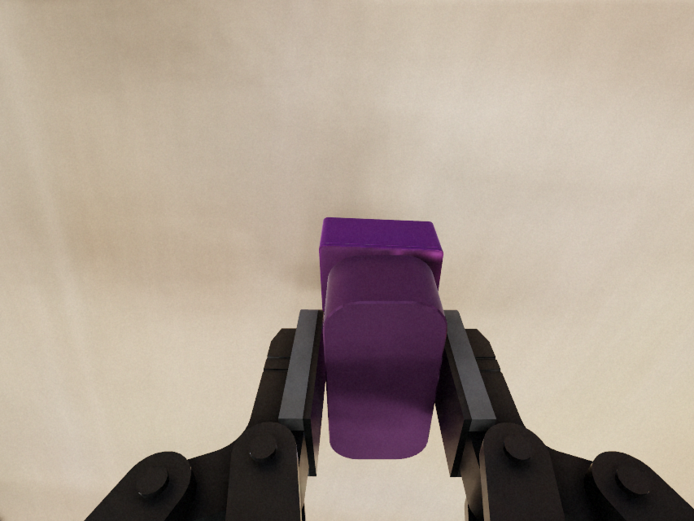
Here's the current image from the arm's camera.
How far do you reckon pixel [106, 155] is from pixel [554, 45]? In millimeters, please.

153mm.

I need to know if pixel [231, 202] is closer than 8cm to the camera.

Nope.

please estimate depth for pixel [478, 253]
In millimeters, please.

160mm.

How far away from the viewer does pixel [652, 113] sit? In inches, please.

5.1in.

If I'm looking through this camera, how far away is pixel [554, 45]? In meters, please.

0.119m.

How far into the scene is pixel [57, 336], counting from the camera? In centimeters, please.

19.0cm.

